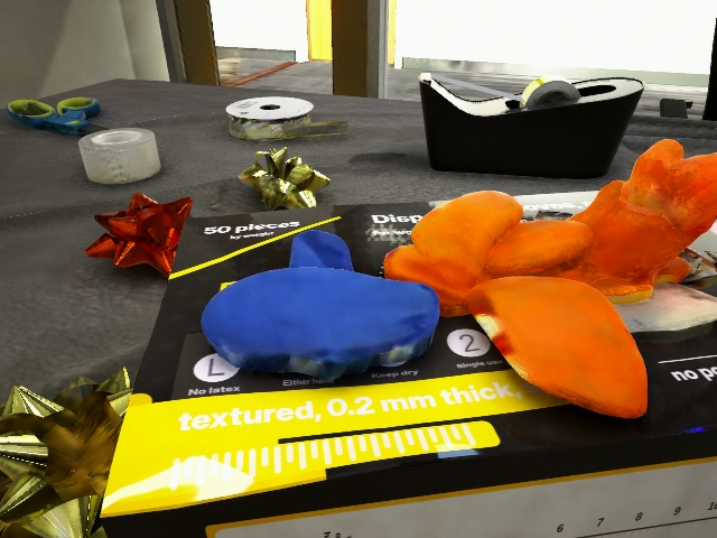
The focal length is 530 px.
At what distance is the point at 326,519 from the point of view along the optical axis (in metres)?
0.108

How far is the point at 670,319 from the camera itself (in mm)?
140

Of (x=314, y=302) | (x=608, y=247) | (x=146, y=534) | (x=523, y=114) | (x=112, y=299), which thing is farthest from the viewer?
(x=523, y=114)

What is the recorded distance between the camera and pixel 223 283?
0.165 metres

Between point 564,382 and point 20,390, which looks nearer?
point 564,382

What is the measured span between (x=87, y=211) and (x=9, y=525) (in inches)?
9.18

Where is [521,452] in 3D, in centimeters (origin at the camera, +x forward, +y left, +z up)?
(10.7, -3.3, -3.7)

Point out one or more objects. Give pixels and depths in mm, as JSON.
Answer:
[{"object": "gold bow", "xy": [291, 192], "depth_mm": 335}, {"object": "black tape dispenser", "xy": [532, 149], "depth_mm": 384}, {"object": "white ribbon spool", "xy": [259, 122], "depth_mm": 467}, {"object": "clear tape roll", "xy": [130, 164], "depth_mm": 384}, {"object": "red bow", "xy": [149, 230], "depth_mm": 267}]

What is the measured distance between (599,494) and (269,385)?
0.079 meters

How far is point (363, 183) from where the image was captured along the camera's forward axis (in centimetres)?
38.9

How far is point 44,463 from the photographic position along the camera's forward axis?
148 mm

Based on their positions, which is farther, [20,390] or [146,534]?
[20,390]

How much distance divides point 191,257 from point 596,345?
0.421 ft

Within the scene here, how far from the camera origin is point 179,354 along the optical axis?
13.2 cm

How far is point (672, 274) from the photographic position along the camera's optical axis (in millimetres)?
161

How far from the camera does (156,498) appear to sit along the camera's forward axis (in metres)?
0.100

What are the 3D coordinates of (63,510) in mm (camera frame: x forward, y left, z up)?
(143, 80, -66)

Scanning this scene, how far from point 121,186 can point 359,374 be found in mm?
322
